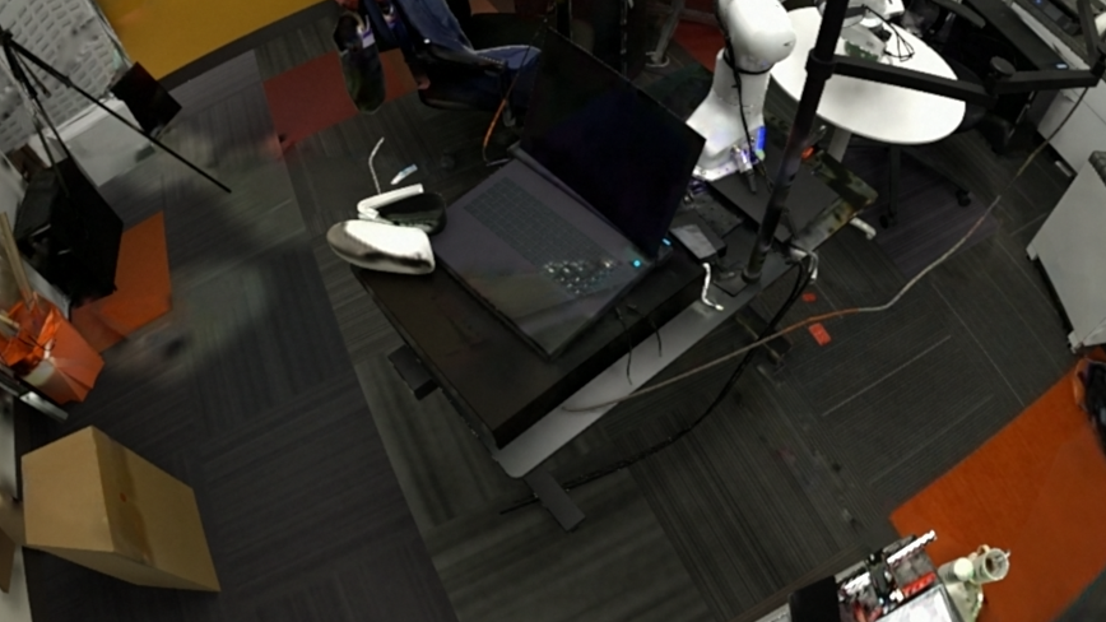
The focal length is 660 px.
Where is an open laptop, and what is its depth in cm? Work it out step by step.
Pixel: (509, 238)
Edges: (494, 313), (642, 90)
Apparent span = sqrt((642 - 494)^2 + (313 - 90)^2) = 268 px
Physical span: about 45.1 cm
Distance = focal length * physical span / apparent span = 660 * 45.1 / 268 = 111.1 cm
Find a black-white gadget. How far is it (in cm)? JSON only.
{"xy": [387, 237], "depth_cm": 113.6}
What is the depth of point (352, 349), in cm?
209.3
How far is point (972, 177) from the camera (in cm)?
227.4
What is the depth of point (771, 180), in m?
1.269
